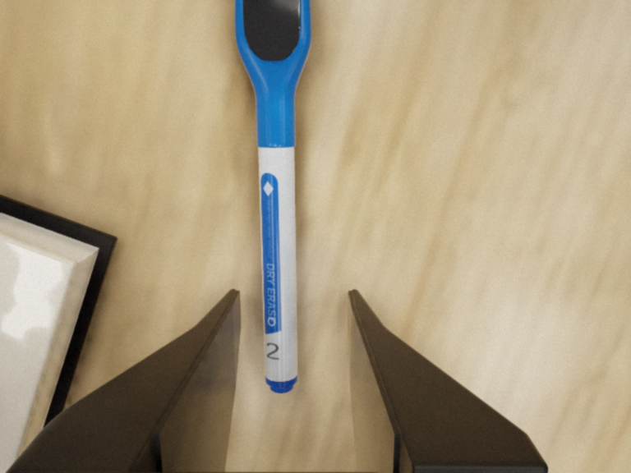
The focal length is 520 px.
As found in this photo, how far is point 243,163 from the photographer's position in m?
0.152

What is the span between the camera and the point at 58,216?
0.153 m

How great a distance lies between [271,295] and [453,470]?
83mm

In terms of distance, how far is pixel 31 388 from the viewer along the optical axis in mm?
131

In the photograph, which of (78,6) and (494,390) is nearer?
(78,6)

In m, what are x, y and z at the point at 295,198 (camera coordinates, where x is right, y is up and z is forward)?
(-0.006, 0.011, 0.154)

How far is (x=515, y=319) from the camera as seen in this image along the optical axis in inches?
6.38

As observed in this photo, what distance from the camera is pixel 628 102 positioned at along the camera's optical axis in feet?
0.488

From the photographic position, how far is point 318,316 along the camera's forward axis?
0.162 m

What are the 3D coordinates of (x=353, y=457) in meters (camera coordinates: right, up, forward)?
(0.013, -0.073, 0.172)

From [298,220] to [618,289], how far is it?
10.1 cm

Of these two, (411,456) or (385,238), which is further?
(385,238)

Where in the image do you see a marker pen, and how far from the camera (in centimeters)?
[278,320], 15.3 centimeters

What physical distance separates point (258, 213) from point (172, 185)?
2.6 centimetres

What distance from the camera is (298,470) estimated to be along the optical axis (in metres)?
0.173

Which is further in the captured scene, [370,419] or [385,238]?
[385,238]

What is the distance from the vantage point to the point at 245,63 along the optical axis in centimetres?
13.8

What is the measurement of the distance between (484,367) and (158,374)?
106mm
